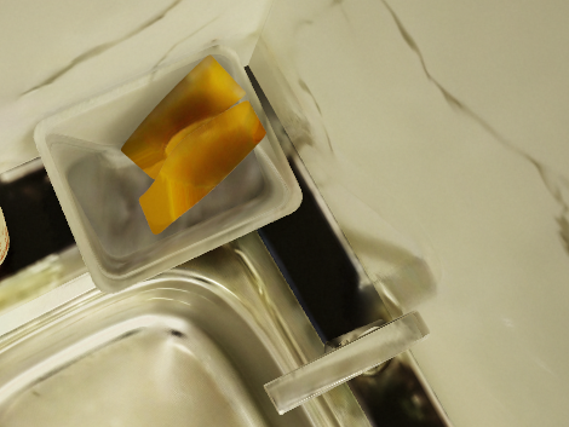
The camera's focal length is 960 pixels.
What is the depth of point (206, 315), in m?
1.11
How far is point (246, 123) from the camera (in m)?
0.94
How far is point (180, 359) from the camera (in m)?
1.17
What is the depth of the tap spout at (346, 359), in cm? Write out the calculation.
Actual span ≈ 2.7 cm
Opposite edges: (340, 346), (355, 376)
Apparent span = √((355 - 340)² + (376 - 346)²) = 34 px
Depth = focal length · actual span / apparent span = 960 · 2.7 / 34 = 76.2 cm
